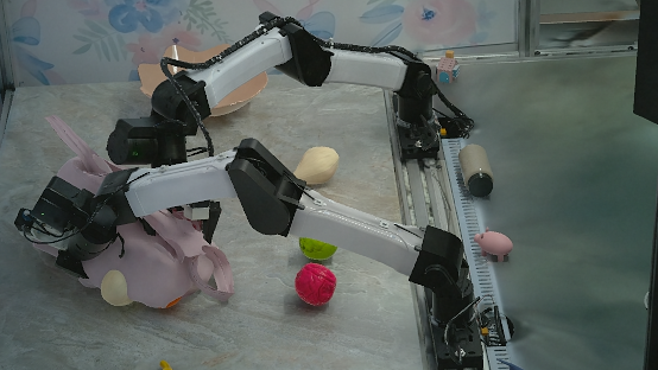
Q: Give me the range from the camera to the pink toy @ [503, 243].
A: The pink toy @ [503, 243] sits about 2.92 m away.
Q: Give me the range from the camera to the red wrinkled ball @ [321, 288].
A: The red wrinkled ball @ [321, 288] sits about 2.81 m away.
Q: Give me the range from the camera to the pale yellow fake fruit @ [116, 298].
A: The pale yellow fake fruit @ [116, 298] sits about 2.83 m away.
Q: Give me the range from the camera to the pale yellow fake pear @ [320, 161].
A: The pale yellow fake pear @ [320, 161] sits about 3.12 m away.
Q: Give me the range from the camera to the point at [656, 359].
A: The point at [656, 359] sits about 2.43 m away.
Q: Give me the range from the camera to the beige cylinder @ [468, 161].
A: The beige cylinder @ [468, 161] sits about 3.11 m away.
